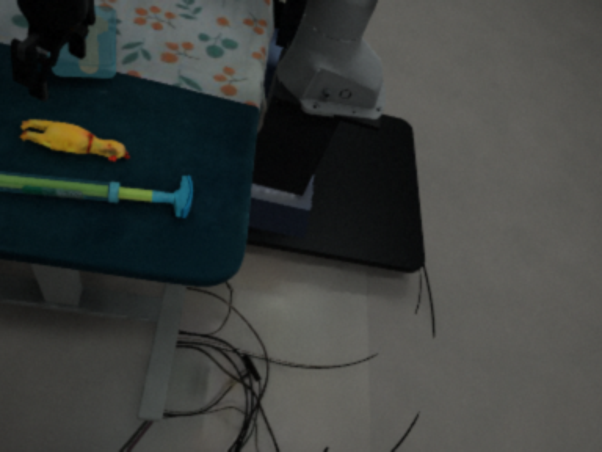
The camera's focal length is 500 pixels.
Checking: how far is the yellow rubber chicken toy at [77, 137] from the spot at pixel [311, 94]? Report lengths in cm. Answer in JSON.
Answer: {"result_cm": 41.5}
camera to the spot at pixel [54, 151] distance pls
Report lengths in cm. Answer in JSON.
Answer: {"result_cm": 75.1}
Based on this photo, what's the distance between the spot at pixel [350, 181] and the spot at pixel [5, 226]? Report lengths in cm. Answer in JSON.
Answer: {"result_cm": 111.0}
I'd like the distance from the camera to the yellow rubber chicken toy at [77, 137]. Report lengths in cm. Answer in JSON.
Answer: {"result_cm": 73.2}
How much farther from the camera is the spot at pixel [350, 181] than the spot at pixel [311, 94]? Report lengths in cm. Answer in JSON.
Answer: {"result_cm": 69.1}
